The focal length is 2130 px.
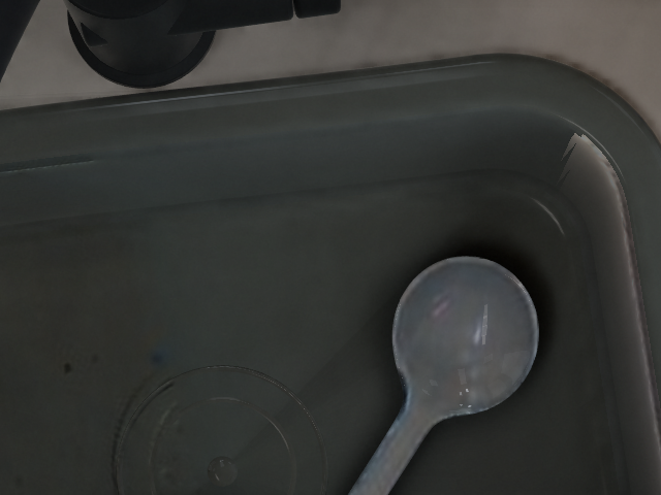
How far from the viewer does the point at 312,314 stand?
0.580 meters

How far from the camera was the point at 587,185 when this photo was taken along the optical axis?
548 mm

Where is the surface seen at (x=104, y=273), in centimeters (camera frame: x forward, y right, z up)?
(58.1, -6.1, -0.7)

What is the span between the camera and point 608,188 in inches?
20.71

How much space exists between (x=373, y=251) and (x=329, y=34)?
7.8 centimetres

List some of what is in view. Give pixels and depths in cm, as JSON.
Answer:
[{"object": "utensil", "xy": [464, 369], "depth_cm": 57.5}]

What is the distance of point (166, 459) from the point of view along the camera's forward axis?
1.887 feet

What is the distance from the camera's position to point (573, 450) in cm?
57.6

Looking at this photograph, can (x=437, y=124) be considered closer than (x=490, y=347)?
Yes

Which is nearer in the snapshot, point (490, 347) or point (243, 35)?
point (243, 35)

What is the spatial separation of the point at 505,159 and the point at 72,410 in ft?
0.442

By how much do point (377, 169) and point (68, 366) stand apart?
100 mm

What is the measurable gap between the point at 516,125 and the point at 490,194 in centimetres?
5.4

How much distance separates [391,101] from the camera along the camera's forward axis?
51.9cm

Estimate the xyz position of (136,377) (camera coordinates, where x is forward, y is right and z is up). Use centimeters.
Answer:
(57.8, -5.2, -3.5)

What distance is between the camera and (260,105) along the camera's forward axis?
0.519 m

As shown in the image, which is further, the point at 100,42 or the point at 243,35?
the point at 243,35

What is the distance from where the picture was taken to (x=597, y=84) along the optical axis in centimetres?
52.1
